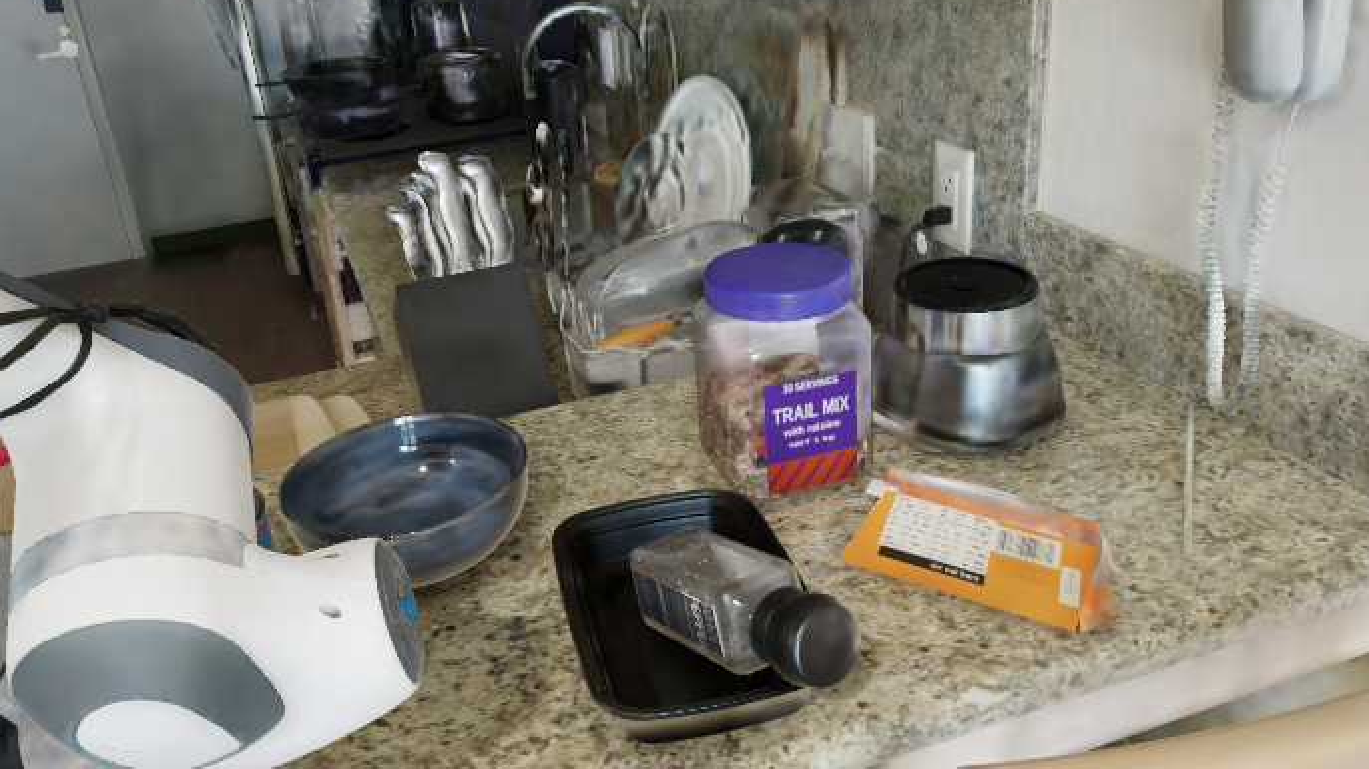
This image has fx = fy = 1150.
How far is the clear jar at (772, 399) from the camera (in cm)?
94.0
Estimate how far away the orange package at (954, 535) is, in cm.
75.1
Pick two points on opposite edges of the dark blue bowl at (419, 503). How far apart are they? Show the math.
Physical span ≈ 17.3 cm
Edges: (289, 530), (527, 471)
Span in the image = √((527 − 289)² + (530 − 471)²) = 245 px
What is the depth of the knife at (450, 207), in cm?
119.7
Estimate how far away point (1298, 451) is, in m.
0.891
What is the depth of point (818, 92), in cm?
152.6
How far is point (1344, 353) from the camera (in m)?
0.833
